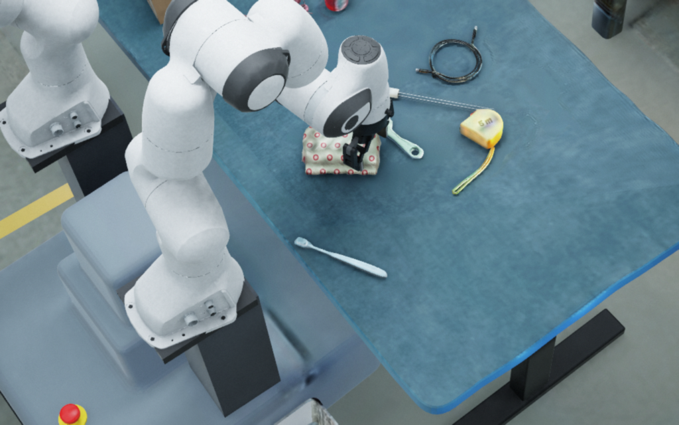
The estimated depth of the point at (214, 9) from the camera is 2.06 meters.
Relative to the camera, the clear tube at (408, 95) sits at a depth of 2.78 meters.
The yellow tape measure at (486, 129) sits 2.71 meters from the camera.
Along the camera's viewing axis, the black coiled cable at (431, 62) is 2.82 meters out.
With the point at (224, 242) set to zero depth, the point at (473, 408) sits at 0.98 meters.
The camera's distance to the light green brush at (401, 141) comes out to 2.74 meters.
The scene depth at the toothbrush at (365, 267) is 2.61 meters.
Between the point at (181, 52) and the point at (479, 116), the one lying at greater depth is the point at (479, 116).
